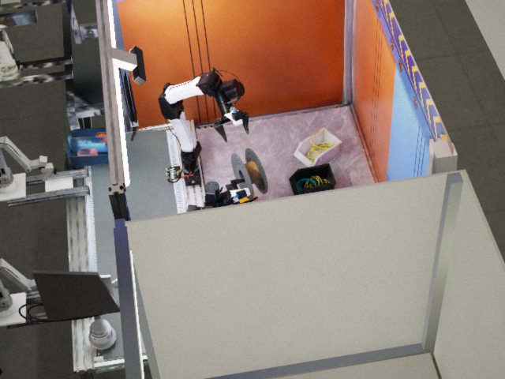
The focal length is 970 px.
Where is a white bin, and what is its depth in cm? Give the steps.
Pixel: (307, 145)
Edge pixels: (300, 160), (336, 137)
Span in pixels = sqrt((336 - 300)^2 + (160 - 137)^2) = 43 px
True span: about 19.1 cm
Distance from the camera = focal length * true span / span in pixels = 970 * 19.1 / 43 = 430.9 cm
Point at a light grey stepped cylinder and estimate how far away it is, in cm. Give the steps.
Pixel: (102, 329)
Edge pixels: (102, 318), (102, 349)
Span in pixels = 349 - 318 = 31 px
True span: about 11.6 cm
Distance from the camera = focal length * true span / span in pixels = 970 * 11.6 / 31 = 363.0 cm
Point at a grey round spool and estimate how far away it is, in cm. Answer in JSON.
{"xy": [256, 170], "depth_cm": 386.4}
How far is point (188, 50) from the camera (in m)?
4.17
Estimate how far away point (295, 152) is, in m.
4.25
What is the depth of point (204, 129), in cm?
443.2
